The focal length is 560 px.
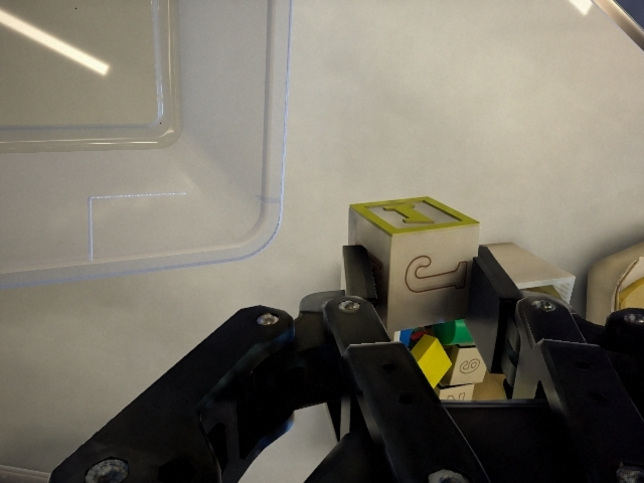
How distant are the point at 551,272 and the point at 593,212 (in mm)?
104

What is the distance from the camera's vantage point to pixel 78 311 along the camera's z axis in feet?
1.017

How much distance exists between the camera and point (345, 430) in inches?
4.24

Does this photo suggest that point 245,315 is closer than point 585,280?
Yes

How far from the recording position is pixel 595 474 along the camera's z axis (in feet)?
0.243

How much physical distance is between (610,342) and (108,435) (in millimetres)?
104

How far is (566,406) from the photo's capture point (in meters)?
0.088

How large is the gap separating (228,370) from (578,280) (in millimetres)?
416

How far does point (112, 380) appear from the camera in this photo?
1.089 ft

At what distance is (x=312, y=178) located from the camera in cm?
33.3

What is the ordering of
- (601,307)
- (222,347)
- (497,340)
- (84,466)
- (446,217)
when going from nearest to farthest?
(84,466) → (222,347) → (497,340) → (446,217) → (601,307)

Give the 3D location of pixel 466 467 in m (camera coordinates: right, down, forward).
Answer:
(0.020, 0.031, 0.075)

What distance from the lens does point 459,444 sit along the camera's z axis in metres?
0.079

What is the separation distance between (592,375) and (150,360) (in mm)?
288

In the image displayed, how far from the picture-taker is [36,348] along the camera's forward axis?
0.309 m

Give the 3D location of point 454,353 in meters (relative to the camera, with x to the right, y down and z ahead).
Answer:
(0.092, 0.078, 0.386)

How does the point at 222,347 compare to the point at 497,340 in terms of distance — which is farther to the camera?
the point at 497,340
